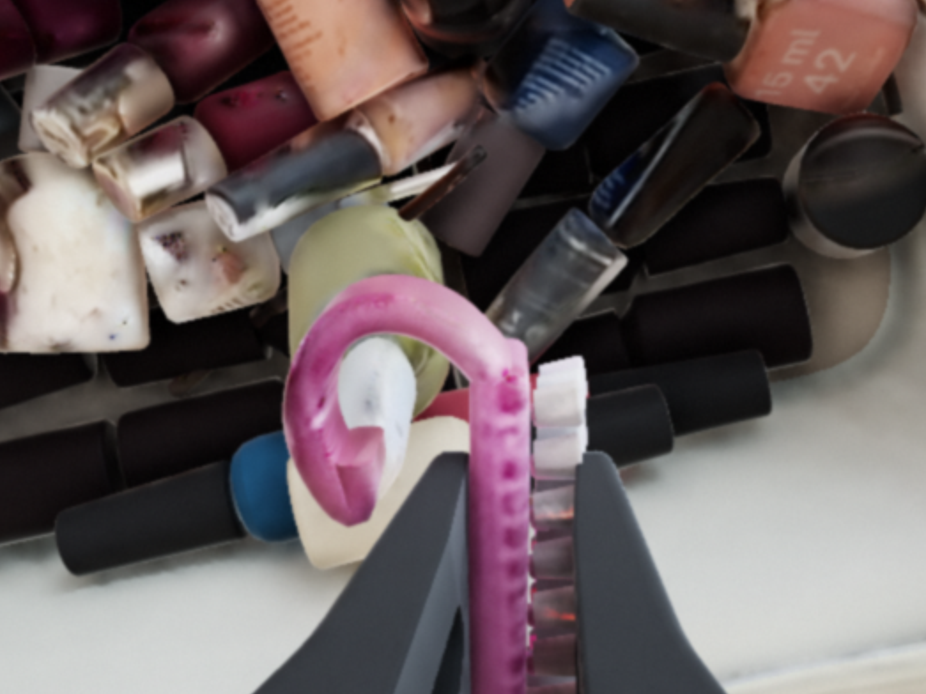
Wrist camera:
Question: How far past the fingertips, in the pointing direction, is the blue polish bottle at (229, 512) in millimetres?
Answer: Approximately 90 mm.

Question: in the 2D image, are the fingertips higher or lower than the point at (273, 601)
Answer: In the 2D image, the fingertips appear higher than the point at (273, 601).

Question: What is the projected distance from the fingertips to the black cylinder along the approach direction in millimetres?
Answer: Still 141 mm.

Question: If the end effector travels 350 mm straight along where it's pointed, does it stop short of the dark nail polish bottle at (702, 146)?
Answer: No

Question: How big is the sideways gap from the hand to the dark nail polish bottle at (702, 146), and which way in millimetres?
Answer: Around 30 mm right.

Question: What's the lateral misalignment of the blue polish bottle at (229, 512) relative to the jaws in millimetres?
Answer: 71 mm left to line up with the blue polish bottle at (229, 512).

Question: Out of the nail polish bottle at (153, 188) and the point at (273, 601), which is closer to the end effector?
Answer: Closest is the point at (273, 601).

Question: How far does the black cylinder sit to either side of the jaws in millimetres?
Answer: Looks like 64 mm right.

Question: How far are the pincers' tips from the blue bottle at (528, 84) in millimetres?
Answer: 149 mm away.

